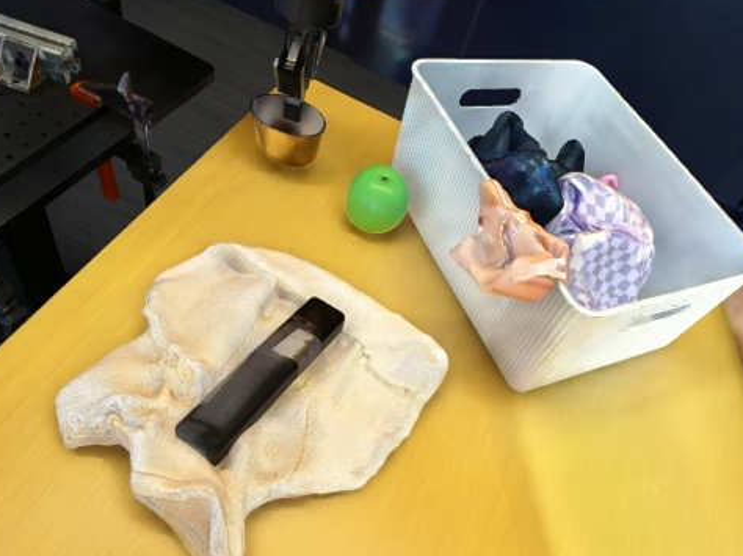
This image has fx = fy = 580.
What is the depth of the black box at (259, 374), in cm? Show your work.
Actual span ~ 4.7 cm
Edge pixels: (244, 360), (281, 394)
Span in pixels = sqrt((281 - 244)**2 + (394 - 360)**2) = 50 px
Distance from the camera = focal length * actual span / span in pixels = 580 * 4.7 / 50 = 54.5 cm
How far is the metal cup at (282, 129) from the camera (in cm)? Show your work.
Actual span ~ 8.3 cm
Edge pixels: (254, 120), (321, 143)
Span in pixels = sqrt((321 - 254)**2 + (143 - 120)**2) = 71 px
Distance from the camera = focal length * actual span / span in pixels = 580 * 8.3 / 71 = 67.8 cm
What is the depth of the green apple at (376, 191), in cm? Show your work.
Actual span ~ 8.0 cm
Edge pixels: (376, 164), (376, 232)
Span in pixels = 232 - 164 = 68 px
Distance from the camera = focal length * actual span / span in pixels = 580 * 8.0 / 68 = 68.2 cm
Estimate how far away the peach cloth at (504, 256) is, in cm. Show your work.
Actual span ~ 8.0 cm
Edge pixels: (478, 286), (534, 224)
Span in pixels = sqrt((534 - 478)**2 + (286 - 224)**2) = 84 px
Distance from the camera = focal length * actual span / span in pixels = 580 * 8.0 / 84 = 55.2 cm
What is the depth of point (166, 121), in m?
1.805
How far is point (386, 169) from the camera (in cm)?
70.4
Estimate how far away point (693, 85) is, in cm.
194.2
